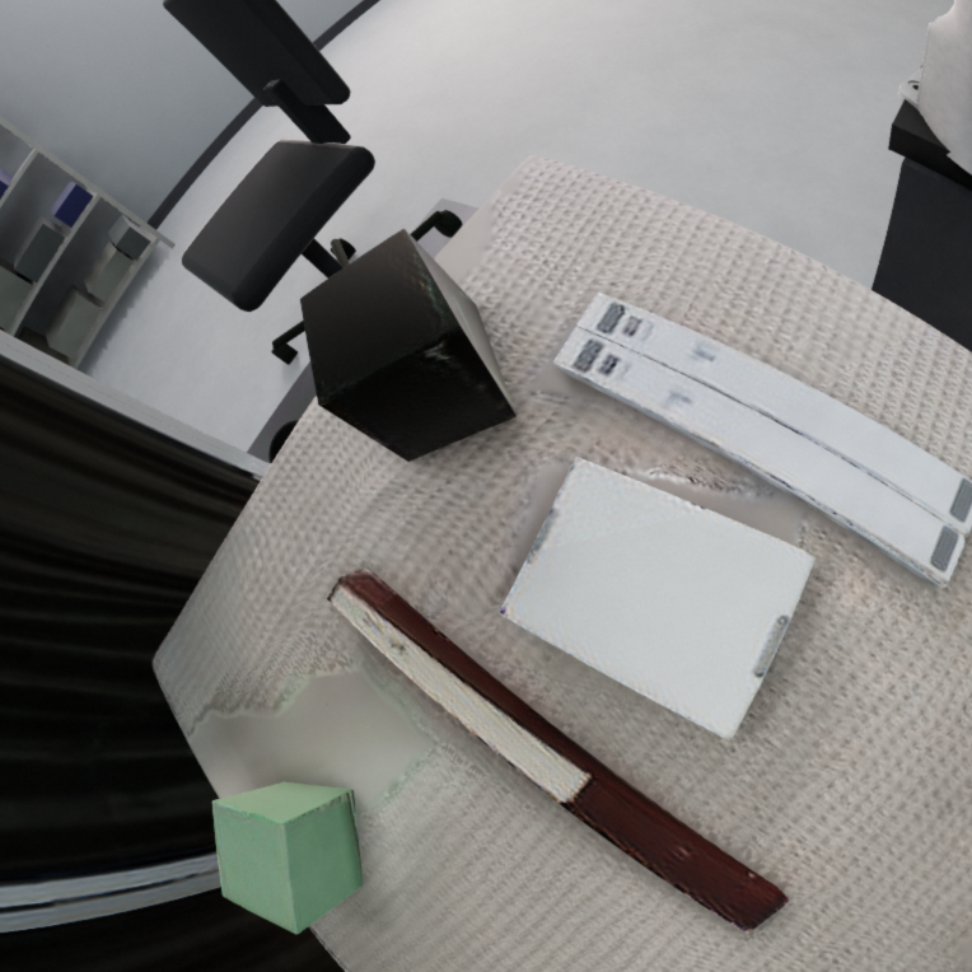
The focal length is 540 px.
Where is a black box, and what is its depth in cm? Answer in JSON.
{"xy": [386, 342], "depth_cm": 27.6}
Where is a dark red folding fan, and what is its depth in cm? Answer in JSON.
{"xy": [663, 846], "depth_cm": 22.3}
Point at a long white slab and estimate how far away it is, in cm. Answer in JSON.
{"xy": [800, 419], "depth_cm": 25.5}
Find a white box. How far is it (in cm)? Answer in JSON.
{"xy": [649, 559], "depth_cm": 24.9}
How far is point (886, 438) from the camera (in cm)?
23.0
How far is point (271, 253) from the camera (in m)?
0.983
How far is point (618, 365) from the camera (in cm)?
31.3
